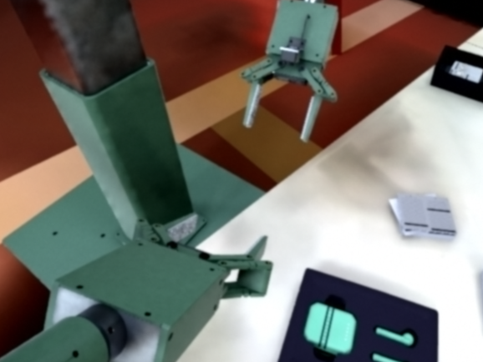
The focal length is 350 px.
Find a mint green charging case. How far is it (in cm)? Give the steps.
Pixel: (328, 329)
Edges: (306, 323), (353, 335)
Size in pixels = √((353 − 306)² + (335 − 323)²) = 49 px
Real size ≈ 5.3 cm
Depth = focal length × real size ÷ size in pixels = 350 × 5.3 ÷ 49 = 37.9 cm
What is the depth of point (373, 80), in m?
2.135
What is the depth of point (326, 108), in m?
1.930
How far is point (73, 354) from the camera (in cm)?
19.0
